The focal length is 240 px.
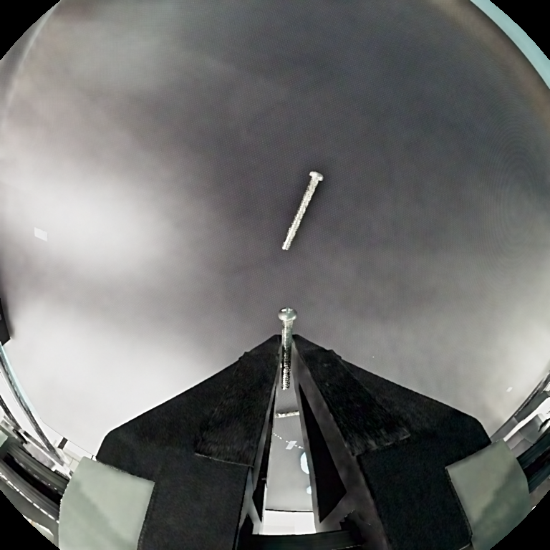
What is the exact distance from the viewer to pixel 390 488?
0.02 m

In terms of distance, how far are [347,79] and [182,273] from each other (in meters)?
0.14

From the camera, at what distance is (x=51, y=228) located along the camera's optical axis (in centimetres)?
12.0

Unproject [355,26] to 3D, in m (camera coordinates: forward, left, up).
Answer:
(0.079, -0.046, 0.142)

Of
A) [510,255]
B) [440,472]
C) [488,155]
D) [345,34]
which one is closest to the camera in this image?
[440,472]

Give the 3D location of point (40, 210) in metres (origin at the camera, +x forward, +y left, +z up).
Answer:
(0.115, 0.177, 0.048)

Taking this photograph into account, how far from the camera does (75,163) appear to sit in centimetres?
10.6

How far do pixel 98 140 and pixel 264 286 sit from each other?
139 millimetres

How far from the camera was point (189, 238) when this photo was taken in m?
0.12

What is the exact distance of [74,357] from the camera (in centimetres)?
16.3

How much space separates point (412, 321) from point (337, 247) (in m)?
0.08

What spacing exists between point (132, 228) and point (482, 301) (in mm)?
254

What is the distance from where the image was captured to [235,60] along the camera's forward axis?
90mm

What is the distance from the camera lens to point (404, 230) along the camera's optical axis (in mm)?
123

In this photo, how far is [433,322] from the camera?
14.6 cm

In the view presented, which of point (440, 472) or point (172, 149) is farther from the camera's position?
point (172, 149)
